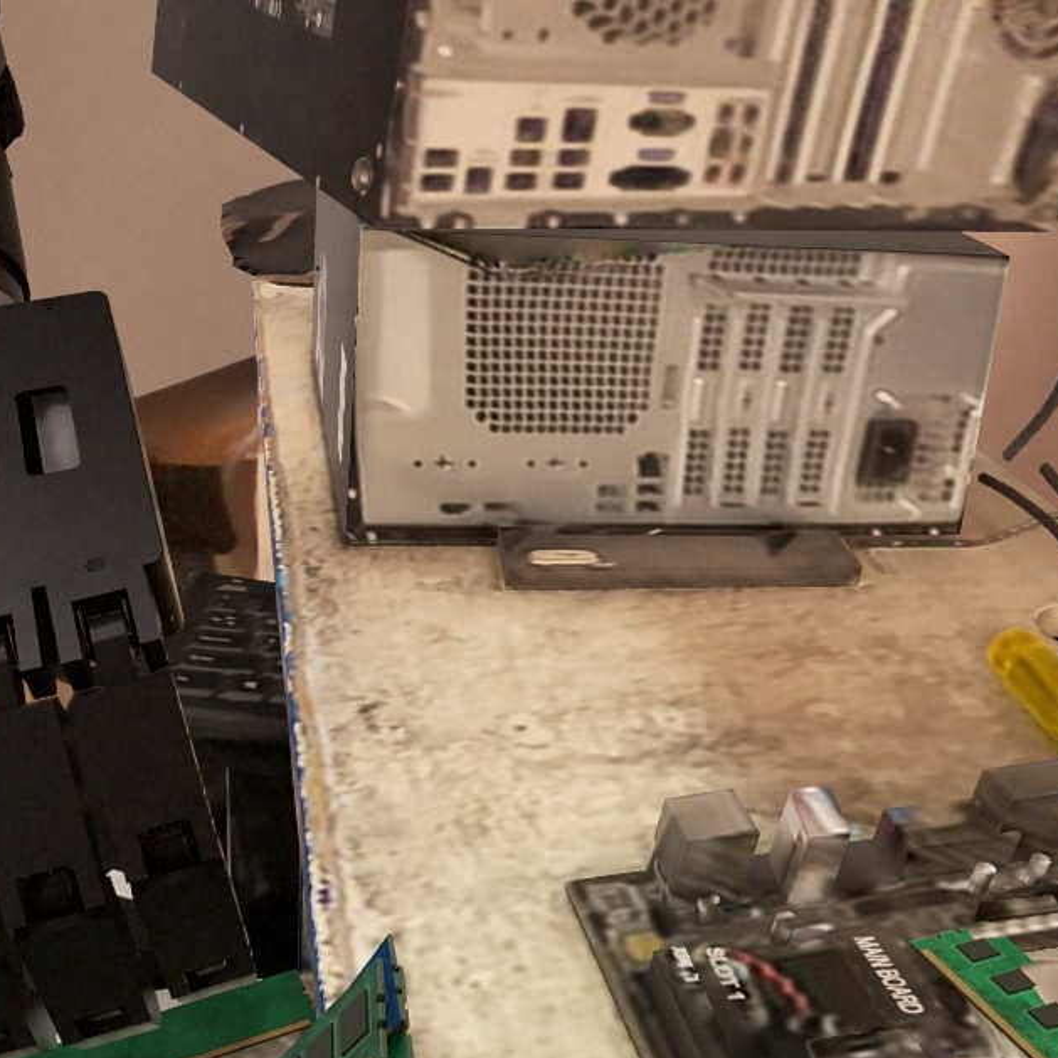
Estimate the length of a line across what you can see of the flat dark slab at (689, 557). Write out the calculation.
Actual span ≈ 17.5 cm
Opposite edges: (499, 557), (857, 557)
Span in pixels = 857 - 499 = 358 px
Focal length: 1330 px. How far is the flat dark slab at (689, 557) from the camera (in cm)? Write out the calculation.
Depth = focal length · actual span / span in pixels = 1330 · 17.5 / 358 = 65.0 cm
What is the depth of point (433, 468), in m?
0.607
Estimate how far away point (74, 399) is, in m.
0.438
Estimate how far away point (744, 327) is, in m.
0.598
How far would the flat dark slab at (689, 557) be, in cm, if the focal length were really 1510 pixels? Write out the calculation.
Depth = focal length · actual span / span in pixels = 1510 · 17.5 / 358 = 73.8 cm
